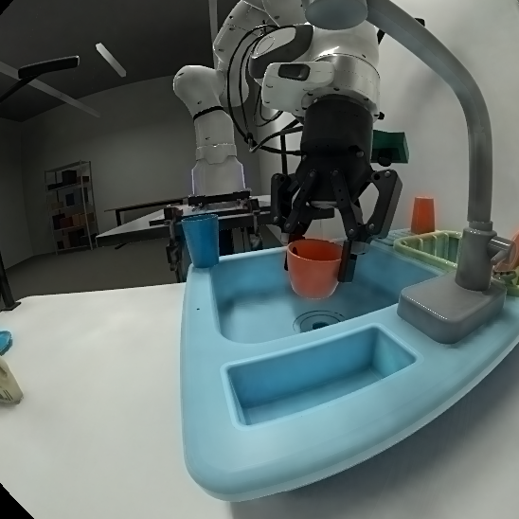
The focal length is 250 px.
spatial distance the yellow dish drying rack seen at (398, 247) to the grey toy faucet seen at (471, 299) = 6.0 inches
gripper opening for the orange cup seen at (313, 276) = 1.8 inches
the orange cup seen at (313, 276) to the light blue toy sink seen at (292, 376) dist = 4.0 inches
the blue cup seen at (201, 241) breadth = 1.4 inches
